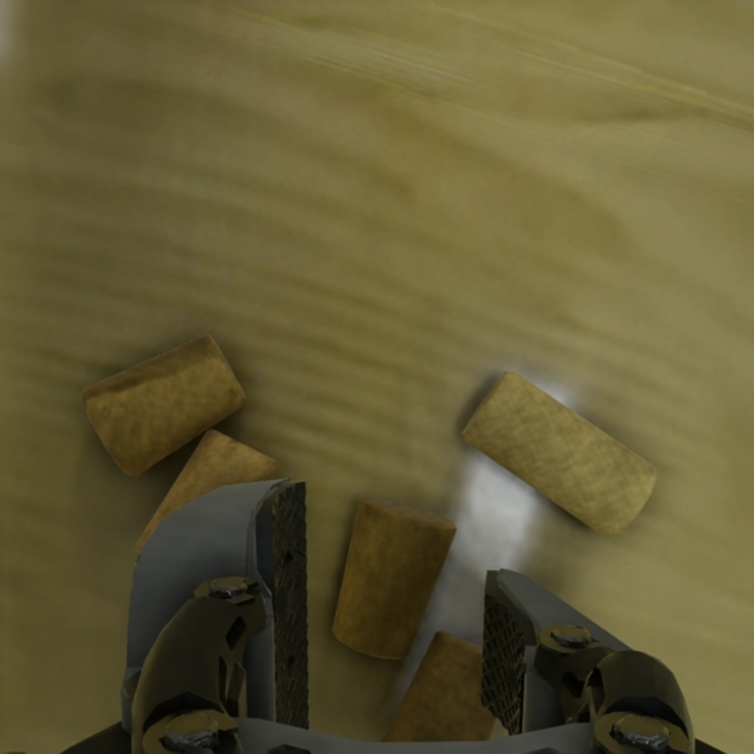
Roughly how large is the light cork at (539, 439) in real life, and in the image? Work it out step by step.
True span ≈ 4.1 cm
Edge pixels: (482, 400), (641, 509)
Span in the image = √((641 - 482)² + (509 - 400)²) = 193 px
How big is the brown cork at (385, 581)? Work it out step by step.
True span ≈ 3.3 cm
Edge pixels: (362, 652), (411, 505)
Span in the image = √((411 - 362)² + (652 - 505)²) = 155 px
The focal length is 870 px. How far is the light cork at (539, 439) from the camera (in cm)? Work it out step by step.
Depth = focal length × true span / span in the image = 870 × 4.1 / 193 = 18.5 cm
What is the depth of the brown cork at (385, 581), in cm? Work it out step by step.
Depth = focal length × true span / span in the image = 870 × 3.3 / 155 = 18.5 cm
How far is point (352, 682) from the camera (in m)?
0.200
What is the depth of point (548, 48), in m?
0.211
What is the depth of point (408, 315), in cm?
20.6
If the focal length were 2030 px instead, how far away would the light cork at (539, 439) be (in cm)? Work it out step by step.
Depth = focal length × true span / span in the image = 2030 × 4.1 / 193 = 43.1 cm
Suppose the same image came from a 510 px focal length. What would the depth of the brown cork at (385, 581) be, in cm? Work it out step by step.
Depth = focal length × true span / span in the image = 510 × 3.3 / 155 = 10.9 cm
